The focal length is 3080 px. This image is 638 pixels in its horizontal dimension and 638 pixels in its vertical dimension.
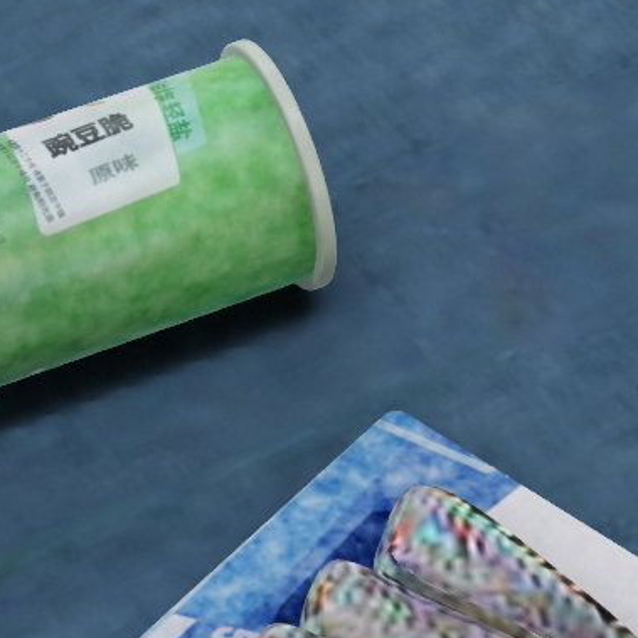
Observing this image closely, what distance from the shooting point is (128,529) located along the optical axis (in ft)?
2.621

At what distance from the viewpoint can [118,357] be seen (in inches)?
33.04

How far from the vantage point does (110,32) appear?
927 millimetres

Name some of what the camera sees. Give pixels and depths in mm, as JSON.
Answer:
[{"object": "green chips can", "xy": [106, 209], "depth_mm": 793}]

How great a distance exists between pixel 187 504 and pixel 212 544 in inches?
0.60

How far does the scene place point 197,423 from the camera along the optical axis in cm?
82.2

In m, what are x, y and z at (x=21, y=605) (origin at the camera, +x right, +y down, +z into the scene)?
(-0.076, 0.073, 0.784)

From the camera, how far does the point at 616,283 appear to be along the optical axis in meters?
0.850

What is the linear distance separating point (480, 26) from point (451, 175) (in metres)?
0.064

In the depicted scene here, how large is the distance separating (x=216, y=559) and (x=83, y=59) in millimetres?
195

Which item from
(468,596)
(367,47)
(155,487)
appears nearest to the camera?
(468,596)

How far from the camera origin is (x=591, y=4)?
92.8cm

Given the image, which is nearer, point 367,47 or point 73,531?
point 73,531

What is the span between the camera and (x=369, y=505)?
0.797 metres

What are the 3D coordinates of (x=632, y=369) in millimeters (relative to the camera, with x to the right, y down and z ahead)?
(84, 14, 829)

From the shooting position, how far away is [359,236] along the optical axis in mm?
866

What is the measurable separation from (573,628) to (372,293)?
5.52 inches

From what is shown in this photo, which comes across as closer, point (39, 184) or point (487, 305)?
point (39, 184)
